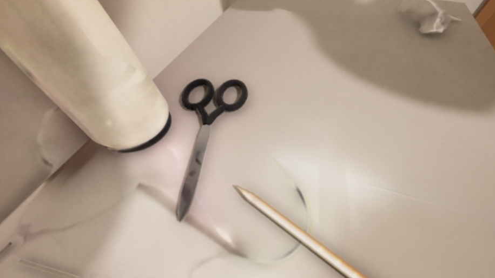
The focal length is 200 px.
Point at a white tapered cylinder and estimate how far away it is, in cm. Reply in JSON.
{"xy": [88, 69], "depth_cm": 9.0}
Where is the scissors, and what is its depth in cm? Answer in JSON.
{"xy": [196, 165], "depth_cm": 12.7}
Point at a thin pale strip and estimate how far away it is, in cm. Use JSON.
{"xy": [35, 265], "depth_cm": 9.6}
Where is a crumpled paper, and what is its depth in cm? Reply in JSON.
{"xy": [430, 20], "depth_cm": 22.9}
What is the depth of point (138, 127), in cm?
12.2
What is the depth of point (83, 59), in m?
0.087
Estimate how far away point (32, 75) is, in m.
0.088
